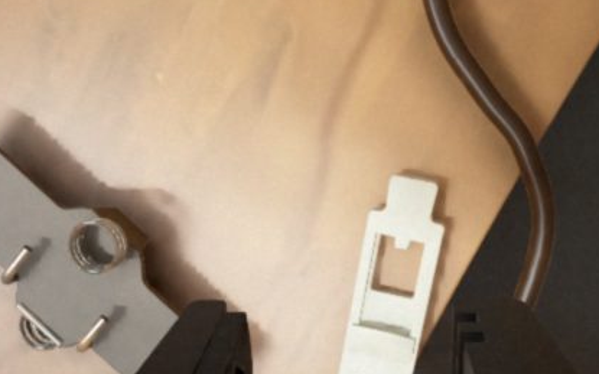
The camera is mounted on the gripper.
**Question:** In this picture, how far from the camera is the dark brown wire at (533, 276)? A rough figure will do. Reply in plain English.
**Answer:** In camera coordinates, the dark brown wire at (533, 276) has a depth of 0.10 metres.

**Question:** In this picture, how far from the camera is the grey metal bracket at (57, 272)? A rough figure will do. Reply in plain English.
**Answer:** In camera coordinates, the grey metal bracket at (57, 272) has a depth of 0.11 metres.

**Question:** In this picture, how far from the camera is the point at (338, 171)? A rough figure will do. Reply in plain English.
**Answer:** In camera coordinates, the point at (338, 171) has a depth of 0.11 metres.

**Question:** In this picture, how far from the camera is the point at (33, 298)? A rough figure will do. Reply in plain English.
**Answer:** In camera coordinates, the point at (33, 298) has a depth of 0.12 metres.

**Question:** In this picture, how far from the camera is the point at (65, 290)? A rough figure will do. Reply in plain English.
**Answer:** In camera coordinates, the point at (65, 290) has a depth of 0.11 metres.

**Question:** In this picture, how far from the camera is the point at (254, 57)? A rough figure will do. Reply in plain English.
**Answer:** In camera coordinates, the point at (254, 57) has a depth of 0.11 metres.

**Question:** Depth reading at the point at (266, 59)? A rough figure will do. Reply in plain English.
**Answer:** The depth of the point at (266, 59) is 0.11 metres.

